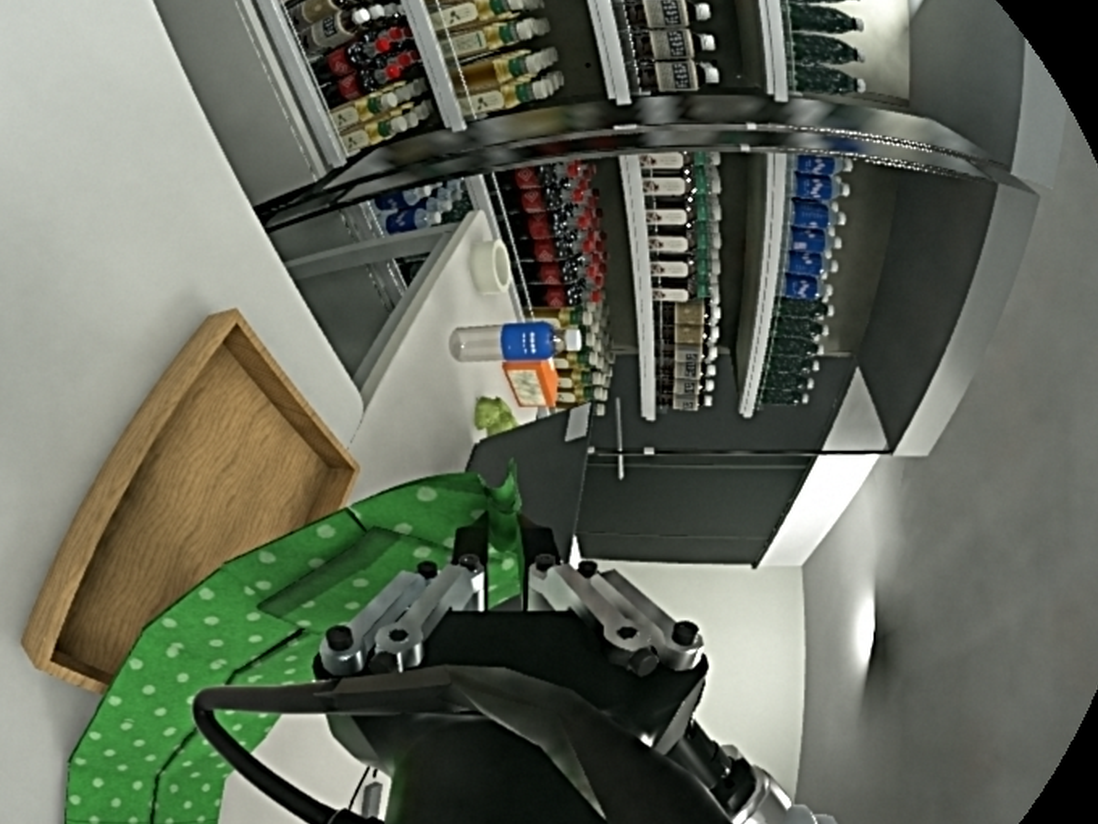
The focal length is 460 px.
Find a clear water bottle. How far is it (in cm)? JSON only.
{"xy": [478, 340], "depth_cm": 70.6}
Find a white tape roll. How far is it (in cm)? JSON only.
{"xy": [481, 259], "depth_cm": 79.5}
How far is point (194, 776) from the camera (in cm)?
24.0
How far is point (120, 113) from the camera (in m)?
0.196
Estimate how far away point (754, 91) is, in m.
0.771
